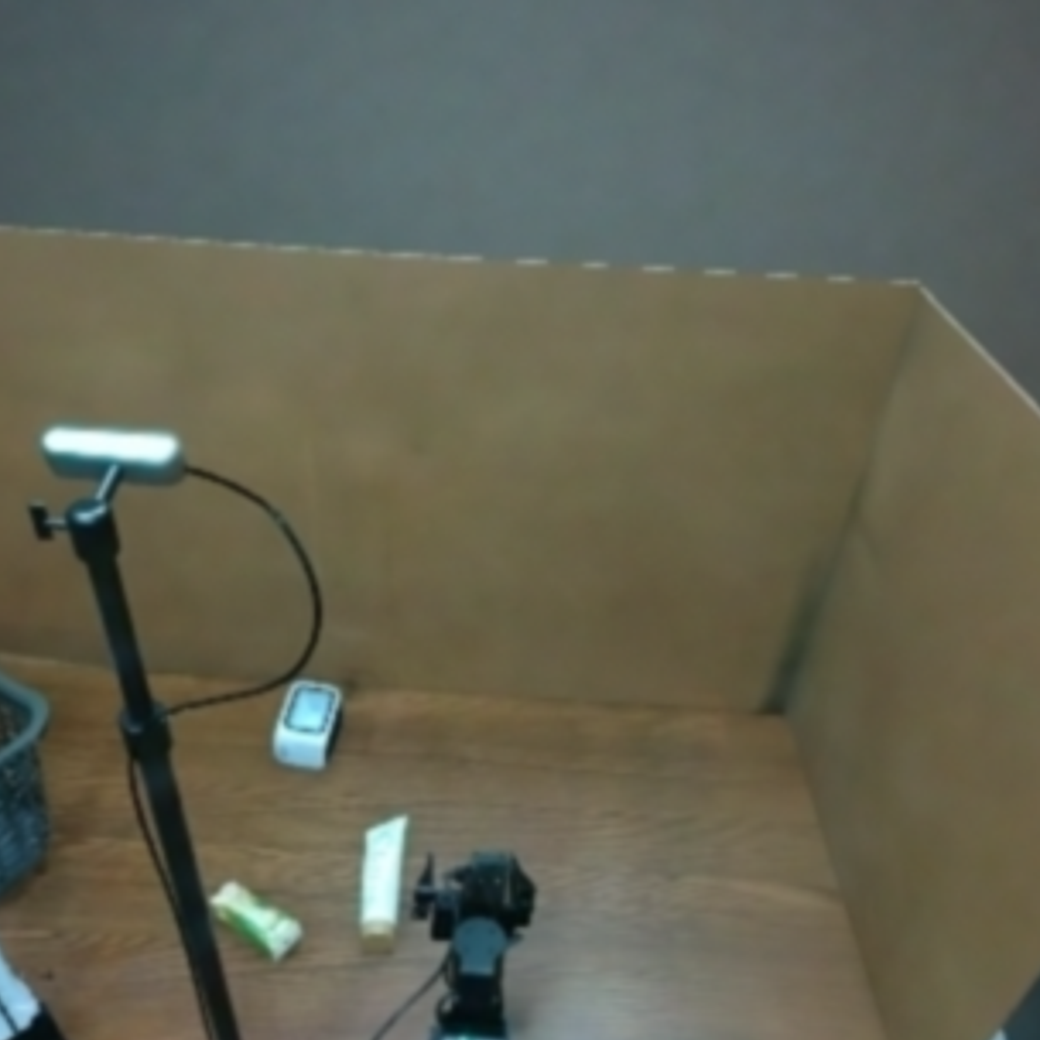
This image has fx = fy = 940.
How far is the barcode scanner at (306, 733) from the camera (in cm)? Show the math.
Actual span ≈ 14.2 cm
Endpoints: (296, 765), (323, 684)
Span in the image = √((323 − 296)² + (765 − 684)²) = 85 px
Distance from the camera = focal length × actual span ÷ span in the image = 940 × 14.2 ÷ 85 = 157.0 cm
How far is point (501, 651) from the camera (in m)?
1.680
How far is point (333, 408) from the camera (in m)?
1.397
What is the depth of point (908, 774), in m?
1.233
